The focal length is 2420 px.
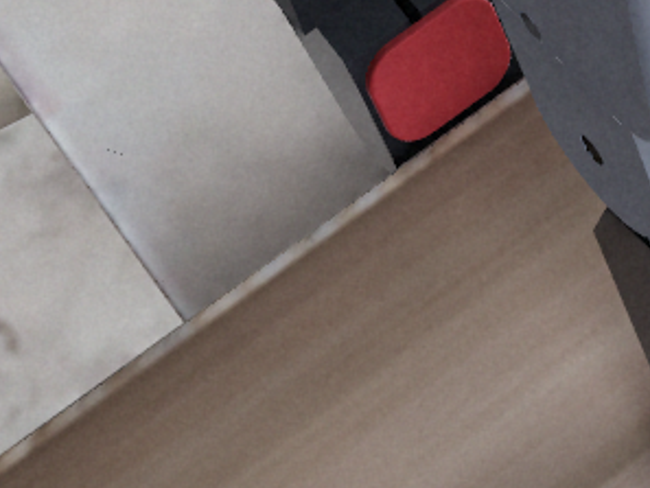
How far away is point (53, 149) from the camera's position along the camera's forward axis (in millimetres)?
1445

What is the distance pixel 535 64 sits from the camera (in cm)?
38.0

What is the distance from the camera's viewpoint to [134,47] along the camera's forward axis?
0.626 metres

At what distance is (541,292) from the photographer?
53.0 centimetres

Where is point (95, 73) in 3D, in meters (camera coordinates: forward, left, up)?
(0.625, 0.059, 0.044)

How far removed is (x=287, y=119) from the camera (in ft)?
1.994

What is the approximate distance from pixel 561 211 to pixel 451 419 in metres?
0.055

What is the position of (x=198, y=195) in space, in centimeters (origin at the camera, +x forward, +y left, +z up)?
(60.3, 3.1, 1.2)

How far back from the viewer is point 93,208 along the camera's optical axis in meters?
1.422

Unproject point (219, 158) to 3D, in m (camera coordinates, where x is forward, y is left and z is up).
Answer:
(0.606, 0.026, 0.021)

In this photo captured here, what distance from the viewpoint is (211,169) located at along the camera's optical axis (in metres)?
0.605

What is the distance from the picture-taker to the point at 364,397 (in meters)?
0.527

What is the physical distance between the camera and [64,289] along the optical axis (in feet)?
4.593
